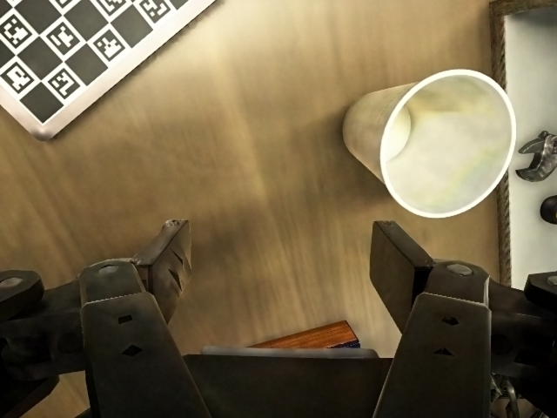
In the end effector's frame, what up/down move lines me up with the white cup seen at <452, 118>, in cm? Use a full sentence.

The gripper's vertical error to the white cup seen at <452, 118>, expressed in its own frame, is 2.9 cm up.

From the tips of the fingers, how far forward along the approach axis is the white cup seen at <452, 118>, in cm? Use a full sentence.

For the fingertips to be even with the white cup seen at <452, 118>, the arm must advance 16.4 cm.

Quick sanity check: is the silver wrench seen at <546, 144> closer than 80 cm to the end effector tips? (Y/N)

Y

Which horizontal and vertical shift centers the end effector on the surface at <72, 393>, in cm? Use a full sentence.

Getting the TCP in line with the surface at <72, 393> takes 18.8 cm to the left and 21.4 cm down.

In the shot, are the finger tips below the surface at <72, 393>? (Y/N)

N.

